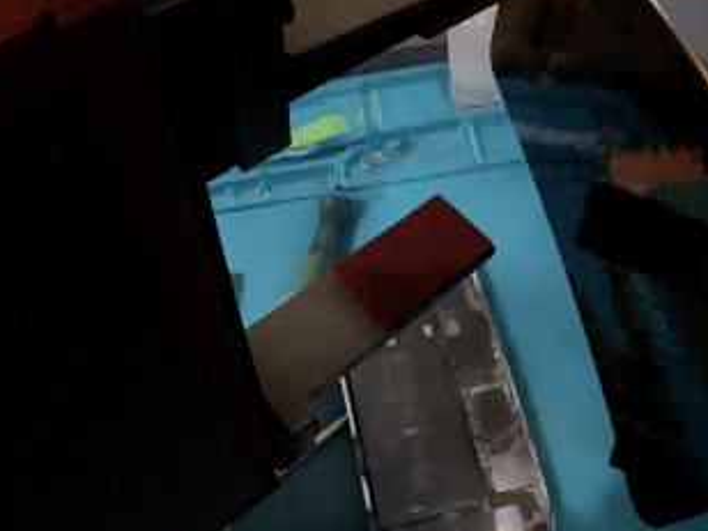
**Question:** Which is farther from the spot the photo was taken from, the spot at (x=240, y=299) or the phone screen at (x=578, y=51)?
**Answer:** spot at (x=240, y=299)

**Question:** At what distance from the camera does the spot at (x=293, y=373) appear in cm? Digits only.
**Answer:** 16.1

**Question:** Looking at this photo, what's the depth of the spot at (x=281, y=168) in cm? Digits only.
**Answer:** 37.8

